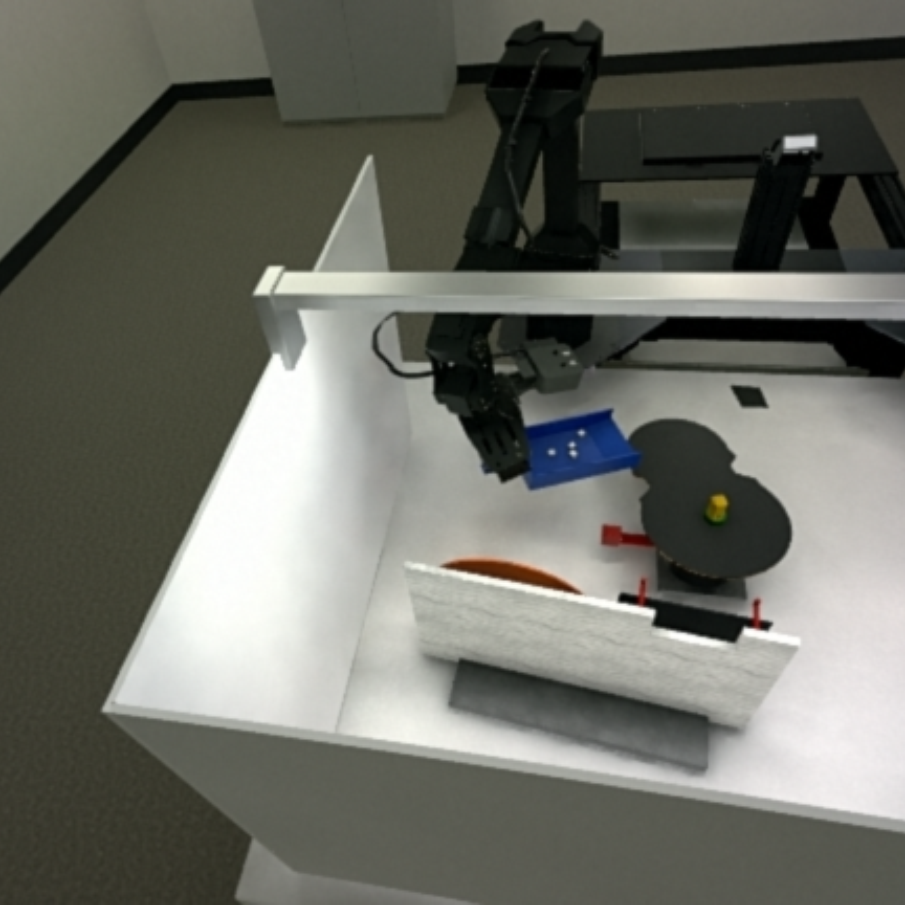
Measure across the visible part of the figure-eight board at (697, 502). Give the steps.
Actual span ≈ 24.3 cm
Endpoints: (632, 432), (762, 572)
Span in the image = √((762 - 632)² + (572 - 432)²) = 191 px
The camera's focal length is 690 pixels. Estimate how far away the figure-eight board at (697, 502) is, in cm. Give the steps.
Depth = focal length · actual span / span in the image = 690 · 24.3 / 191 = 87.8 cm
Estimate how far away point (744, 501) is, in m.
0.829
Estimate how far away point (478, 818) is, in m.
0.408
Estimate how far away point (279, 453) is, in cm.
57.4
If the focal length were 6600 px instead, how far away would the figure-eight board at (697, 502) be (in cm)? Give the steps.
Depth = focal length · actual span / span in the image = 6600 · 24.3 / 191 = 839.7 cm
